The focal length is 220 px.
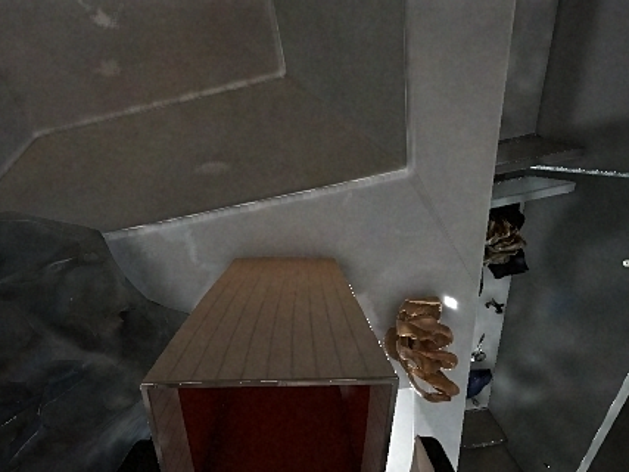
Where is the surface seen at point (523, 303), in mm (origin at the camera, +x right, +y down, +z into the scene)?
(421, 139, 495)

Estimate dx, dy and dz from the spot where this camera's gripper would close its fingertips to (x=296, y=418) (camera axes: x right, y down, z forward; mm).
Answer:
(0, 24, 28)

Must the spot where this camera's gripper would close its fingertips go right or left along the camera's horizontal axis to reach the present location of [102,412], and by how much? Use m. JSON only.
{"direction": "left", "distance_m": 0.091}

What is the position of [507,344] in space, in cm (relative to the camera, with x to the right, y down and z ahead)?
(44.3, 25.6, 56.2)

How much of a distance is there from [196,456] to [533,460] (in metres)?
0.847

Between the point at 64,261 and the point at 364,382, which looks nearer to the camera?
the point at 364,382

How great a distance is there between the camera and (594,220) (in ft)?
1.157

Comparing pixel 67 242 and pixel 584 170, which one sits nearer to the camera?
pixel 67 242

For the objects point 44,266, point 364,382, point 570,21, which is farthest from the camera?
point 570,21

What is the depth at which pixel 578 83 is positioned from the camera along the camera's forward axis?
0.337 metres

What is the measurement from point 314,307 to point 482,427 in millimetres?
880

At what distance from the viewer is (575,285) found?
0.395 m

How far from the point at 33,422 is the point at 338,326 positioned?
0.137 meters

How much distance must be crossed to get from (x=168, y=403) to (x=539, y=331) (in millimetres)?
644

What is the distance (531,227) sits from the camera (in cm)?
44.5

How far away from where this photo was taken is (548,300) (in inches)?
17.44

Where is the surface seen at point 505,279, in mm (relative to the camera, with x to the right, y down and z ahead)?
(400, 94, 511)

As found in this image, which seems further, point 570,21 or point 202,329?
point 570,21

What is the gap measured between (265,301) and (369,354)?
0.046 m

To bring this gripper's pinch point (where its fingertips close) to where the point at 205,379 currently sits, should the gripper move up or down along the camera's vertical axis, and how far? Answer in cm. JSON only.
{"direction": "up", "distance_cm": 3.2}

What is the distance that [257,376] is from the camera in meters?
0.060

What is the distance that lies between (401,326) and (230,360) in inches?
4.81

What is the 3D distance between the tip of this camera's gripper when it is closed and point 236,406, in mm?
51

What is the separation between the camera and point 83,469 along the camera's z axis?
0.285ft

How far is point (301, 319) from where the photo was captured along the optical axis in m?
0.085

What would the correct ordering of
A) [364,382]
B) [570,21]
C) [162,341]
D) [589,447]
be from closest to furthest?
[364,382] < [162,341] < [570,21] < [589,447]

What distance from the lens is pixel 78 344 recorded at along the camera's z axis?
0.098 metres
